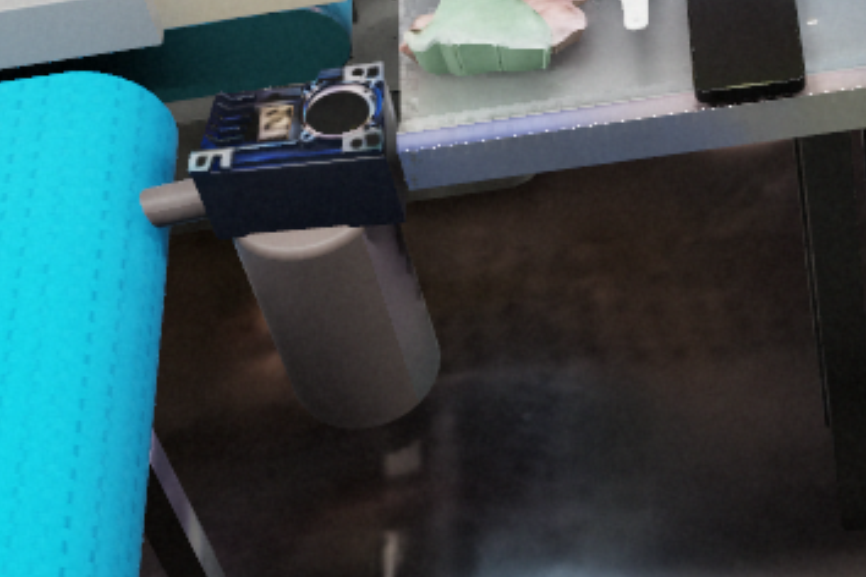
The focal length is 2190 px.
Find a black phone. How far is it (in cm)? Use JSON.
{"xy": [742, 62], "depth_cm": 151.2}
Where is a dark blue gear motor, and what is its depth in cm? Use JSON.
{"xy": [287, 182], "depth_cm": 156.0}
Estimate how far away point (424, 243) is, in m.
2.625
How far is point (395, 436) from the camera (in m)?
2.443
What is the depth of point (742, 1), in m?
1.559
